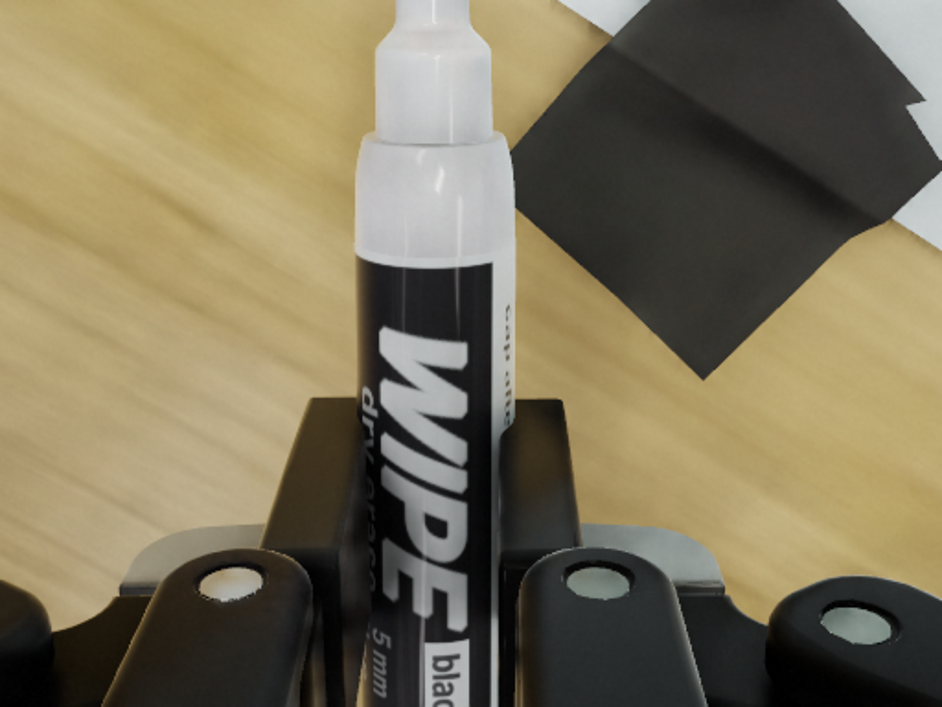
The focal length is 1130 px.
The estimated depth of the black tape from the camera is 17.0 cm.
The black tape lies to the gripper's right.
